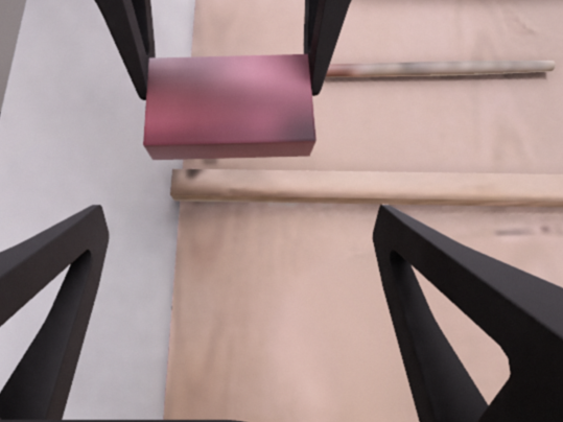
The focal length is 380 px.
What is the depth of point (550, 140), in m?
0.276
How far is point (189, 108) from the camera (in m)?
0.130
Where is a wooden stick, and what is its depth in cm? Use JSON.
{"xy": [467, 66], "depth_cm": 28.5}
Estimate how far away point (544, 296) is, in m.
0.066
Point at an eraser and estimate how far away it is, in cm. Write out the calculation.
Location: (279, 116)
Opposite edges: (145, 109), (313, 105)
Size in pixels = √((313 - 145)² + (109 - 105)²) = 168 px
Real size ≈ 5.7 cm
Depth = focal length × real size / size in pixels = 380 × 5.7 / 168 = 12.9 cm
